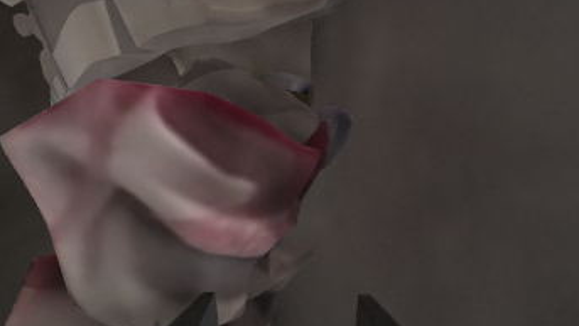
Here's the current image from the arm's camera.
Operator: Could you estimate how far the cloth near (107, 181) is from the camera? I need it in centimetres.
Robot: 9.0 centimetres.
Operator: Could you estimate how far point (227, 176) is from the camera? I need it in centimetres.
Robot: 9.1 centimetres.
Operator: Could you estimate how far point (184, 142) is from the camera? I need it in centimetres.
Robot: 8.3 centimetres.
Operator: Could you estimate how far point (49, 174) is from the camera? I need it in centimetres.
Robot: 9.1 centimetres.
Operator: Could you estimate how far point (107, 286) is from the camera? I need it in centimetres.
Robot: 10.0 centimetres.
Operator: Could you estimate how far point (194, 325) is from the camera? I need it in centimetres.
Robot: 8.5 centimetres.
